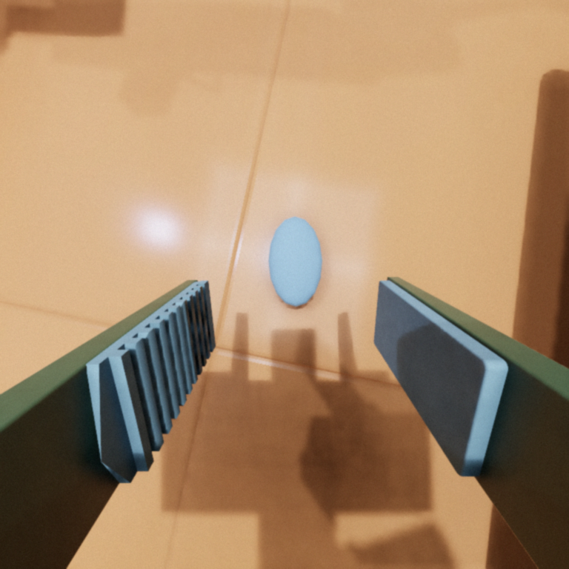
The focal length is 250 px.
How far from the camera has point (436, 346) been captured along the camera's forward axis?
0.049m

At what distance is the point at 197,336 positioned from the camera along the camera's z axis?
0.071 meters

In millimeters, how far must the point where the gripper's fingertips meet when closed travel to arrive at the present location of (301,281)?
58

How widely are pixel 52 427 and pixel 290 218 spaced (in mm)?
132

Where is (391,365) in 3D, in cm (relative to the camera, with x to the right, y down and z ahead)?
(3.0, 2.3, 7.1)

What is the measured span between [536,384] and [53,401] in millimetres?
62

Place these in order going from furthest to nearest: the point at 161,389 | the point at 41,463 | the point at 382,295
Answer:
the point at 382,295, the point at 161,389, the point at 41,463

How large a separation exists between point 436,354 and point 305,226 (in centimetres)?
10.8

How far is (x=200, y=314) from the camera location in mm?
73

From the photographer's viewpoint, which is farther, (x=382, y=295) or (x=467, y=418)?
(x=382, y=295)

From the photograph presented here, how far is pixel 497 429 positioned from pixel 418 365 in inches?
0.72

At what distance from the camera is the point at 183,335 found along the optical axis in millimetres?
61

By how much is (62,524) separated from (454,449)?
60 millimetres

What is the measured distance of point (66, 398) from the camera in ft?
0.110

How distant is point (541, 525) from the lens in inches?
1.25

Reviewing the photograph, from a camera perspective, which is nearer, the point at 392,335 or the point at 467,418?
the point at 467,418

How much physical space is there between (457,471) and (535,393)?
0.021m

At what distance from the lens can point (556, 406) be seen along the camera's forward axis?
0.030m

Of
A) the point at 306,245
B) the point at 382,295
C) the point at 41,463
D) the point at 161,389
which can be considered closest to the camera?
the point at 41,463

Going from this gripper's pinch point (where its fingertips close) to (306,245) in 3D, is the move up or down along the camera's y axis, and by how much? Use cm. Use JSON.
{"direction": "up", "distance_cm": 3.2}

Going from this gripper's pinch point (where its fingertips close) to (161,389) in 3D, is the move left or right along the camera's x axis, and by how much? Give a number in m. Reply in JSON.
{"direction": "left", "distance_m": 0.028}

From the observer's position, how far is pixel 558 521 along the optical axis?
3.0 cm

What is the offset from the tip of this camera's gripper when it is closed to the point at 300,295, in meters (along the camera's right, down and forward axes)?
(0.006, -0.004, 0.058)

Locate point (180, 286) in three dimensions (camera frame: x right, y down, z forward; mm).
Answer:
(-31, 1, 75)

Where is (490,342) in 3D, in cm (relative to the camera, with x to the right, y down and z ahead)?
(3.3, 0.9, 4.0)

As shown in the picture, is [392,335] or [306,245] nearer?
[392,335]

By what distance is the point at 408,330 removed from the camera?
6.0 centimetres
